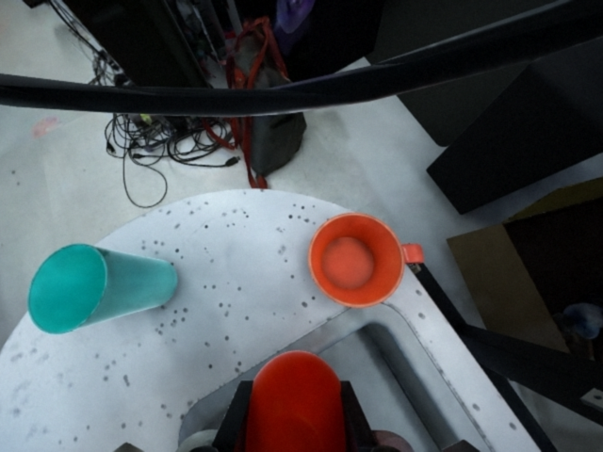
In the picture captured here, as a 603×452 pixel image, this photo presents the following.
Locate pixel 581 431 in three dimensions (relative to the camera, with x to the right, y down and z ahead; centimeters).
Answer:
(73.7, 54.2, 56.9)

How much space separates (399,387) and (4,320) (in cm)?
135.8

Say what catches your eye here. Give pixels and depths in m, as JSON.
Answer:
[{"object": "red cup", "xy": [354, 279], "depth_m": 0.163}, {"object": "teal cup", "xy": [73, 289], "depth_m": 0.135}]

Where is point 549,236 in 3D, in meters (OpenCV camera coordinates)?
(0.683, 0.030, 0.594)

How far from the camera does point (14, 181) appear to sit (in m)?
0.926

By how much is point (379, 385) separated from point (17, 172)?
1.608m

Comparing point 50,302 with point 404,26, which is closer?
point 50,302

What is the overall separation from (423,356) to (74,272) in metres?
0.242

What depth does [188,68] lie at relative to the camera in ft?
2.316

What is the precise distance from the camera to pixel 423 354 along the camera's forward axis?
14.9 centimetres

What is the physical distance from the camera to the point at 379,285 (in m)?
0.141

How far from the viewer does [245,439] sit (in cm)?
7.8

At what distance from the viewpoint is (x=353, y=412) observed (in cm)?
7.8

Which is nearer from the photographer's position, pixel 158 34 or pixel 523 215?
pixel 523 215

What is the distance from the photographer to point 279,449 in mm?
74

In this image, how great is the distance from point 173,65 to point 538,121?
96.4 centimetres

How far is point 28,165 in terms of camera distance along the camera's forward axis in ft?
3.089

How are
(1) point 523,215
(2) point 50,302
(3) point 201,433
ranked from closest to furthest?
(3) point 201,433 < (2) point 50,302 < (1) point 523,215
